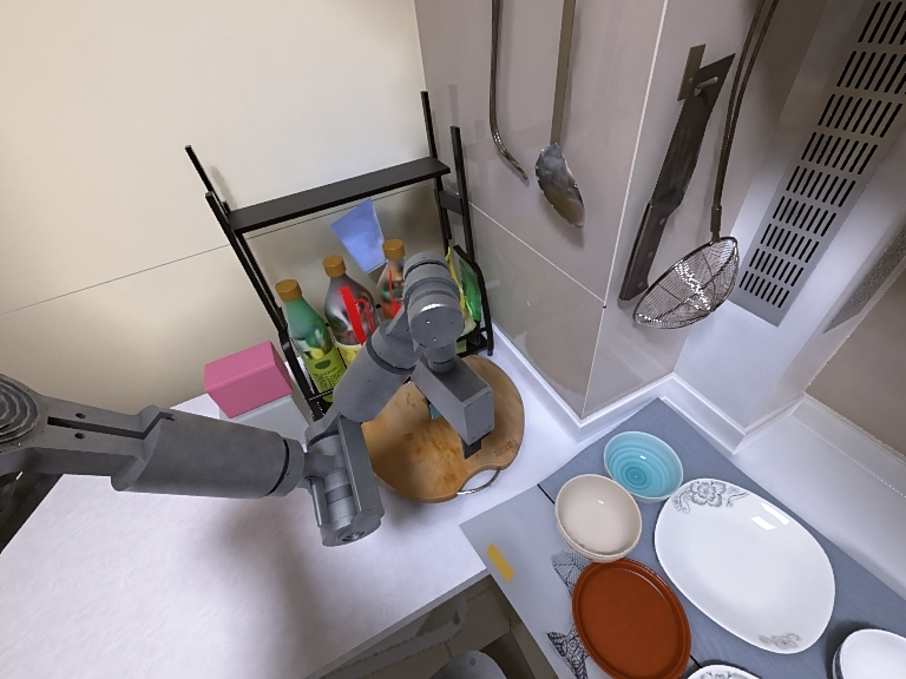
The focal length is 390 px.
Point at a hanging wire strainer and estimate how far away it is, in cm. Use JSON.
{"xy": [722, 164], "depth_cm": 41.7}
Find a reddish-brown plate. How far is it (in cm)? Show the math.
Location: (609, 619)
Edges: (573, 618), (687, 618)
Size in the image = 687 − 573 = 114 px
Physical size ≈ 15.0 cm
Depth = focal length × physical size / size in the image = 390 × 15.0 / 114 = 51.3 cm
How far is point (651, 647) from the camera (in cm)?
51.2
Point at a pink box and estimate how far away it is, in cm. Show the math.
Location: (253, 369)
Edges: (235, 353), (258, 407)
Size in the image = √((258 − 235)² + (407 − 353)²) = 59 px
Physical size ≈ 10.4 cm
Depth = focal length × physical size / size in the image = 390 × 10.4 / 59 = 68.7 cm
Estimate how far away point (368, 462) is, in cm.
45.1
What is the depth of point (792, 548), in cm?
56.6
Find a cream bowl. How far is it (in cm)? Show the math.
Location: (608, 516)
Edges: (568, 546), (626, 489)
Size in the image = √((626 − 568)² + (546 − 489)²) = 81 px
Physical size ≈ 12.7 cm
Depth = focal length × physical size / size in the image = 390 × 12.7 / 81 = 61.1 cm
